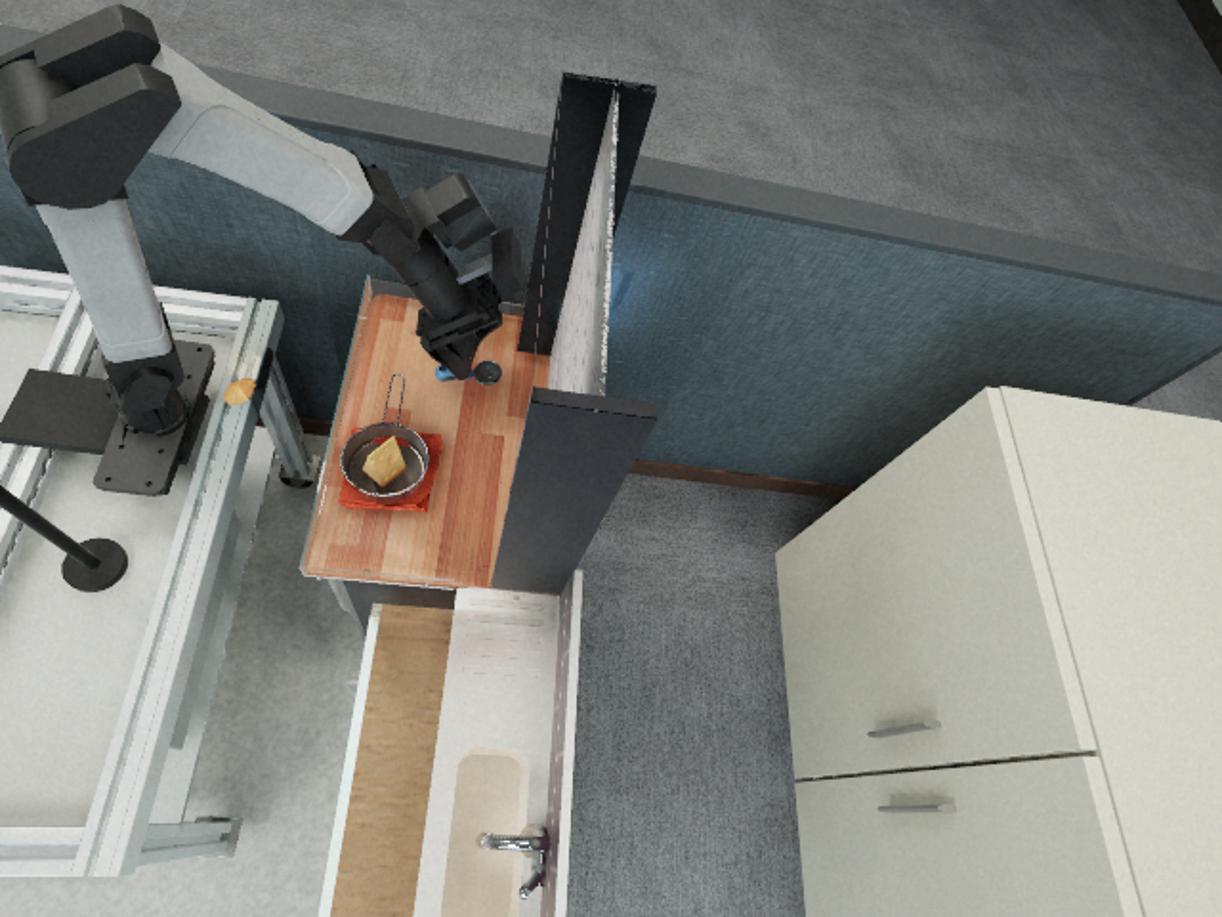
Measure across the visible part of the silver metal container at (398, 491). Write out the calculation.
Real span: about 8.5 cm
Edges: (368, 426), (427, 467)
Span in the image = sqrt((427 - 368)^2 + (467 - 426)^2) = 72 px
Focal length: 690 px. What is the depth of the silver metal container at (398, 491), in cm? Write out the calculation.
Distance from the camera = focal length * real span / span in the image = 690 * 8.5 / 72 = 81.5 cm
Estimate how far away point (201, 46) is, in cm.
187.3
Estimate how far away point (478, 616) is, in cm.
79.6
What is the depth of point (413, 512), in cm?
83.3
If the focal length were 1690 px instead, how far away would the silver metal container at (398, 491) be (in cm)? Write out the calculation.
Distance from the camera = focal length * real span / span in the image = 1690 * 8.5 / 72 = 199.5 cm
